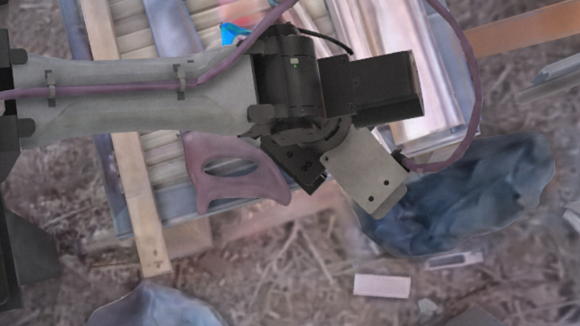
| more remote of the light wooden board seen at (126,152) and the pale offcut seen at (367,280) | the pale offcut |
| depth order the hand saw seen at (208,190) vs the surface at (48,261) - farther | the surface at (48,261) |
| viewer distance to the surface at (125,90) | 0.89 m |
